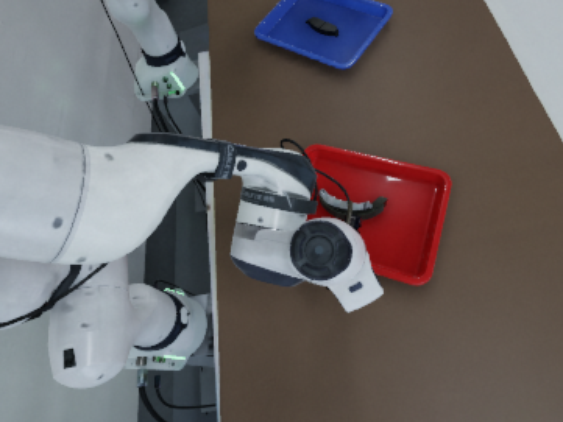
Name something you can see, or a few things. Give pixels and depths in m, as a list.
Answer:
- blue tray [373,14]: 1.043 m

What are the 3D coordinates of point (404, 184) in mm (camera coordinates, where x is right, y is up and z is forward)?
(276, 60, 812)

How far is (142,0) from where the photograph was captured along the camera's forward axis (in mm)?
887

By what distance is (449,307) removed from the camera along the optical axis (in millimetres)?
695

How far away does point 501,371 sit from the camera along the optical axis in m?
0.639

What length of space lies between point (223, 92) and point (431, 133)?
0.563 metres

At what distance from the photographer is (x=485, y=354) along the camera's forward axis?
2.144ft

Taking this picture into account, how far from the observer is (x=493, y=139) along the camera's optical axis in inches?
32.35

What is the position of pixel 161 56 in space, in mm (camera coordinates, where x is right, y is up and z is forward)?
(-361, 468, 1098)

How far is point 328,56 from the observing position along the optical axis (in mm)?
1009

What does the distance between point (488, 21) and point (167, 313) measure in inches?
42.43

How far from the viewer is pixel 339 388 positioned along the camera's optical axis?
67.4cm

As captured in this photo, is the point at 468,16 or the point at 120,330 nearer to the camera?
the point at 120,330

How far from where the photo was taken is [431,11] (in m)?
1.014

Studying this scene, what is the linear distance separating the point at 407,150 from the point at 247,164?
1.777ft

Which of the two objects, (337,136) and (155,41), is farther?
(155,41)

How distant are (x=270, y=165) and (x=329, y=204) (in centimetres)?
36.6
